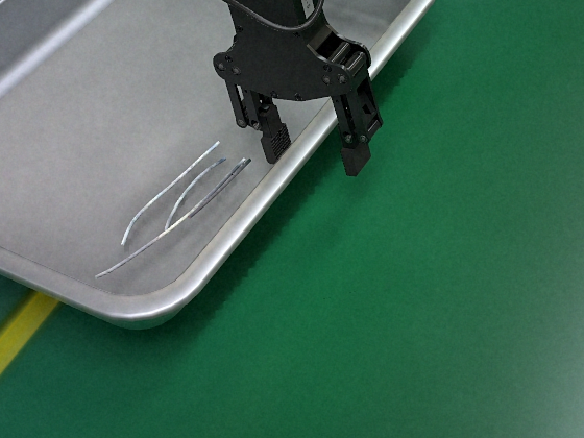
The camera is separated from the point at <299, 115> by 31.1 inches.
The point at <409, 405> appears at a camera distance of 24.7 inches.
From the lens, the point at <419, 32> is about 33.6 inches away.
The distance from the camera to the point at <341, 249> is 27.8 inches.
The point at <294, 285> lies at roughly 27.1 inches from the camera.
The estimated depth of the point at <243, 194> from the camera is 29.1 inches.
